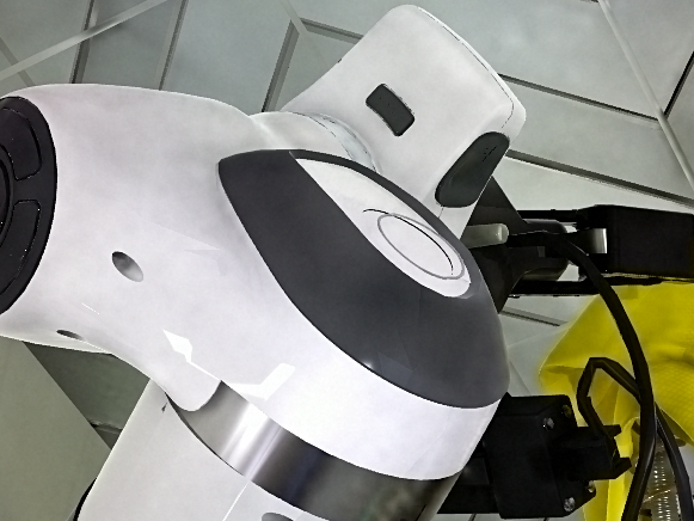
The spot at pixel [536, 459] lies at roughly 612 millimetres from the camera.
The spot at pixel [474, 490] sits 633 millimetres from the camera.
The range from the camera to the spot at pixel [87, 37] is 970 millimetres.
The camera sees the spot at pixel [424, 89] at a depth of 619 millimetres.
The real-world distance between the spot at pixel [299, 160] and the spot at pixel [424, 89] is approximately 91 millimetres.
